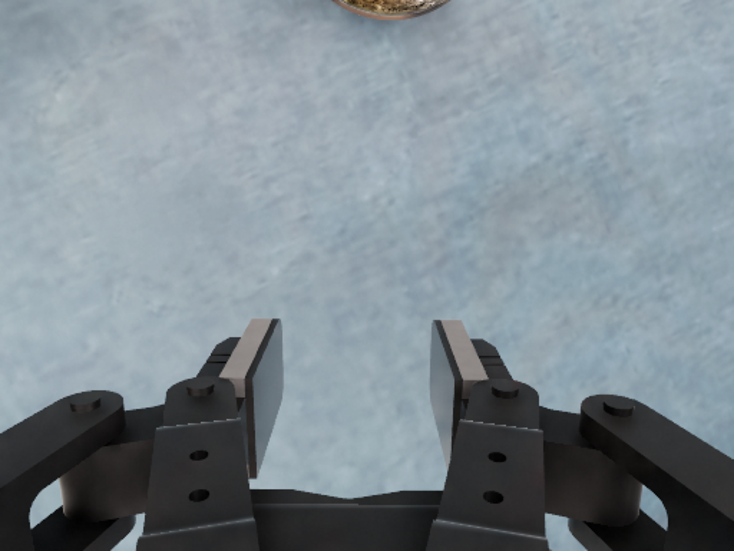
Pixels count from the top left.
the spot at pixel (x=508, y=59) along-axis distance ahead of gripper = 5 inches
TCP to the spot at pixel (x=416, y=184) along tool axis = 5 inches
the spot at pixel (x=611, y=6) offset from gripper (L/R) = 4 inches to the right
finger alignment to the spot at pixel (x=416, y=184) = 1 inch to the right / 1 inch up
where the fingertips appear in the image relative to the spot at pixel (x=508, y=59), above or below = below
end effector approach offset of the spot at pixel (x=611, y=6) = 6 inches
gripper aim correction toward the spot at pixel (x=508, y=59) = 2 inches to the right / 3 inches up
